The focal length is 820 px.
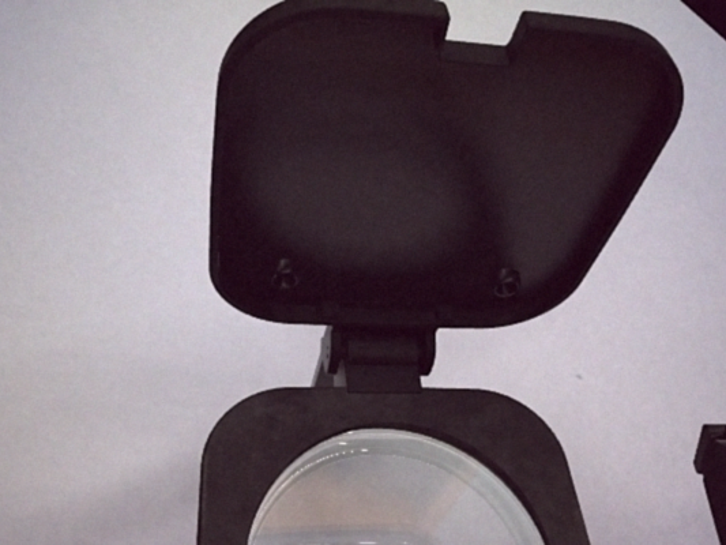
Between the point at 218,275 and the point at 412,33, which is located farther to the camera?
the point at 218,275

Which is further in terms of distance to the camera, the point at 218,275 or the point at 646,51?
the point at 218,275

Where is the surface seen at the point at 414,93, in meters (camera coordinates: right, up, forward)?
(0.008, 0.028, 0.127)

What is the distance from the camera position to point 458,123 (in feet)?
0.435

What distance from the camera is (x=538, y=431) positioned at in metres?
0.170

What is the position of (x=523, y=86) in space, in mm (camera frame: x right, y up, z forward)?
(25, 29, 128)

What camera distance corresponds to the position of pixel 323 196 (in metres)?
0.143

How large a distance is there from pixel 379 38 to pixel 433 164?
0.028 meters

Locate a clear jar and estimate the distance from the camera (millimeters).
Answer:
(388, 188), 143 millimeters

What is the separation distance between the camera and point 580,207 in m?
0.152

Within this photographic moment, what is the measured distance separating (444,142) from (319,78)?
0.082ft

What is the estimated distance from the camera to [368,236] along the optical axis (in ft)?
0.501

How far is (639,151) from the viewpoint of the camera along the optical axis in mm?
141

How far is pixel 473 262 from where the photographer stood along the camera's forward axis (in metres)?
0.162

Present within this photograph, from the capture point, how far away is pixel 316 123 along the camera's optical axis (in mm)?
130

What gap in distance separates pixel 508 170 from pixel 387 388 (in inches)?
2.12

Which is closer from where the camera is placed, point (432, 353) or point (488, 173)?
point (488, 173)

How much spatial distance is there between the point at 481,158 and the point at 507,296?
4.2 centimetres
